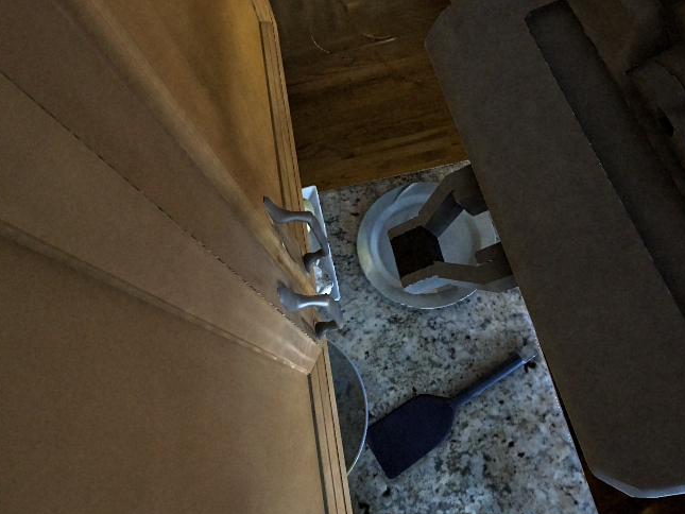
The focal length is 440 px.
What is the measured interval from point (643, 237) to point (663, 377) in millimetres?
43

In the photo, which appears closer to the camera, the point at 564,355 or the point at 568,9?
the point at 564,355

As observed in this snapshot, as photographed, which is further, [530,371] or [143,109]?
[530,371]

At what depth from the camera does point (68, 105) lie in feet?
0.274

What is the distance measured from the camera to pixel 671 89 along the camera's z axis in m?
0.132

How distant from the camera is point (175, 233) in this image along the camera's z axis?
0.404 feet

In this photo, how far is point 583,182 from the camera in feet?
0.496

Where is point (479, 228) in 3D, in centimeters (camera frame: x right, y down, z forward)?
(28.1, -5.8, 90.5)

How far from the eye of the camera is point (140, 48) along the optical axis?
128 mm

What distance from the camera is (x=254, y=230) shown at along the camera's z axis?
0.751 ft

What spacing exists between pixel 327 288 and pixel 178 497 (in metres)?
0.754

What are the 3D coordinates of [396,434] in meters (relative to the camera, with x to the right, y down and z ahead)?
(0.098, 0.325, 0.804)

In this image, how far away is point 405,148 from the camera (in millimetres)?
2077

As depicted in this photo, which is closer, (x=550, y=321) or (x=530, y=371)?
(x=550, y=321)

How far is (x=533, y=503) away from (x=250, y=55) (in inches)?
31.54

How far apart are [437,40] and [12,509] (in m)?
0.211

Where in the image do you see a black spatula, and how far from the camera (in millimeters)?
(388,441), 802 millimeters

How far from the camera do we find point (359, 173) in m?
2.063
